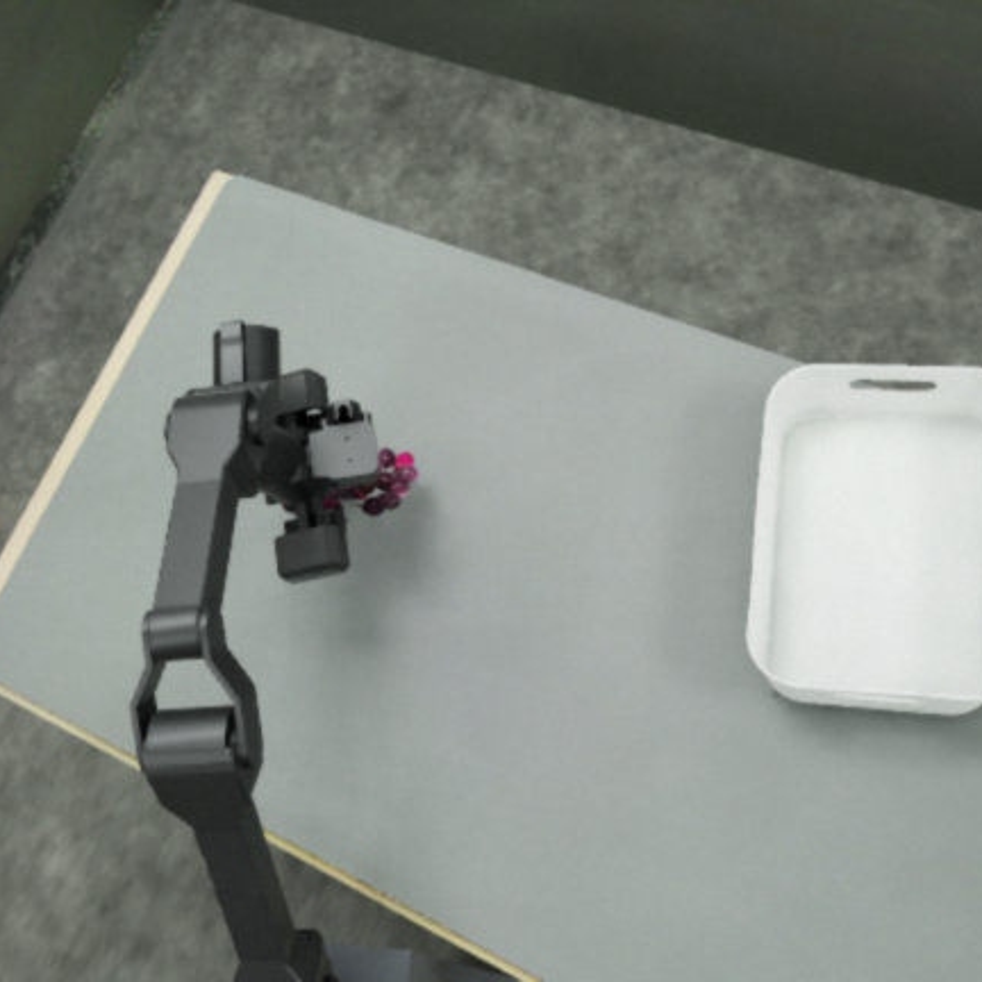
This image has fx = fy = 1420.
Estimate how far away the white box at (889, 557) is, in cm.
121.7
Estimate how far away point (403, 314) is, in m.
1.463
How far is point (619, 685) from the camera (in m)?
1.269
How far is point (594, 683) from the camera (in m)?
1.276
